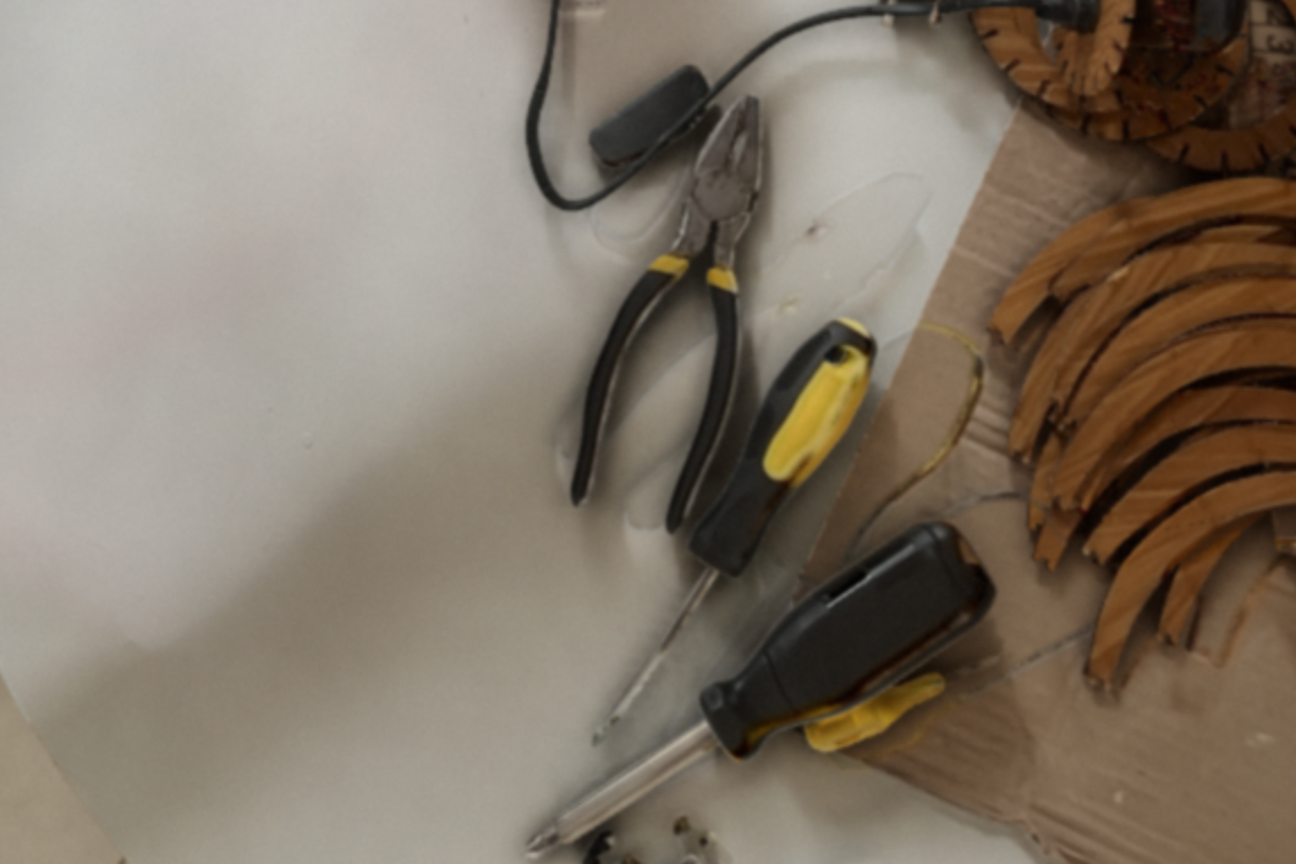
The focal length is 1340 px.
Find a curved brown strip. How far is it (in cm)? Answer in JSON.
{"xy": [1037, 274], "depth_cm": 48.2}
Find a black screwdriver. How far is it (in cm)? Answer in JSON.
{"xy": [820, 659], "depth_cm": 43.0}
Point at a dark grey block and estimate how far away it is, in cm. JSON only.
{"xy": [628, 134], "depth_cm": 48.3}
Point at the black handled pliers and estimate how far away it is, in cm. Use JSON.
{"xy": [728, 201], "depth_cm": 47.8}
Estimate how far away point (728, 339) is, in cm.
46.7
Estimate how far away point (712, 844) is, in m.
0.45
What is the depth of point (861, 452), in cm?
47.4
